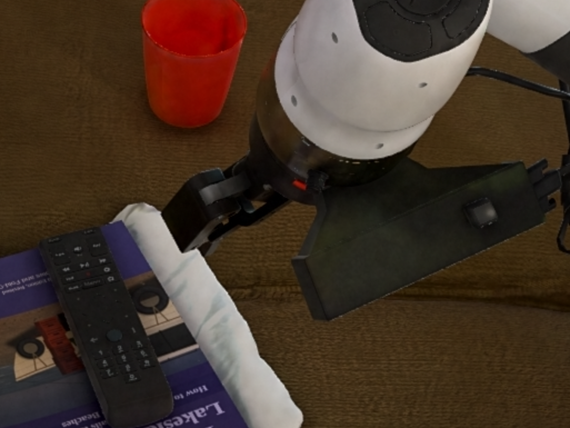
- How far away from the viewer does pixel 230,261 sit?
1) 4.13 m 2) 1.04 m 3) 2.07 m
- 3
- What's the camera depth reading for the red cup seen at 206,21?
1) 0.91 m 2) 2.14 m 3) 0.59 m 4) 1.39 m
- 2
- how far the black remote seen at 109,308 from pixel 195,135
1) 0.77 m 2) 0.22 m 3) 0.51 m 4) 0.33 m
- 2
- The black remote seen at 109,308 and pixel 315,65: which is further from the camera?
1) the black remote seen at 109,308 2) pixel 315,65
- 1
